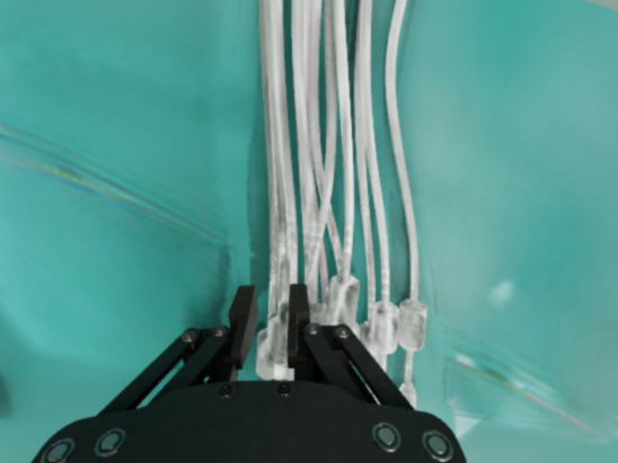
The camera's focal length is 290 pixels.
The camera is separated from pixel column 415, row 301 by 18.6 centimeters.
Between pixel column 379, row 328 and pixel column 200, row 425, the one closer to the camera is pixel column 200, row 425.
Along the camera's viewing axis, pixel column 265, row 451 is 5.9 centimeters out.
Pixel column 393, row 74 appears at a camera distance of 13.8 centimeters.
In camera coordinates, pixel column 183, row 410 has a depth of 6.7 centimeters.
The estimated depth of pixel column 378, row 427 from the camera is 6.4 centimeters.
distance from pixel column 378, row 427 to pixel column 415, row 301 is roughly 13.3 centimeters
